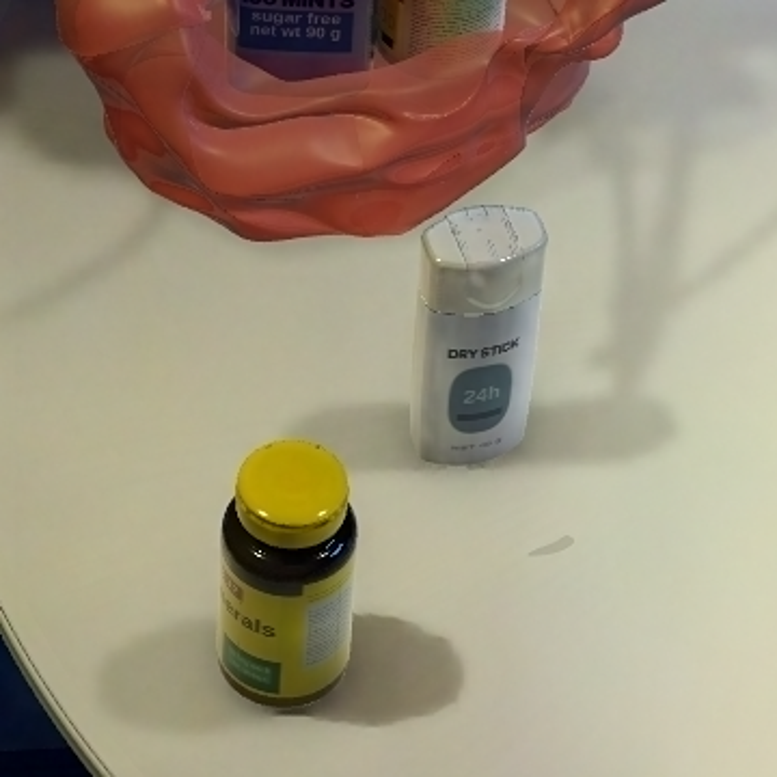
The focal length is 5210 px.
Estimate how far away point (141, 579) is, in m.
1.981
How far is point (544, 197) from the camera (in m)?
2.126
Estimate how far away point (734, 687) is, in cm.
197.4
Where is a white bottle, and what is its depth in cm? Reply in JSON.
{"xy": [454, 380], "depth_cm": 198.9}
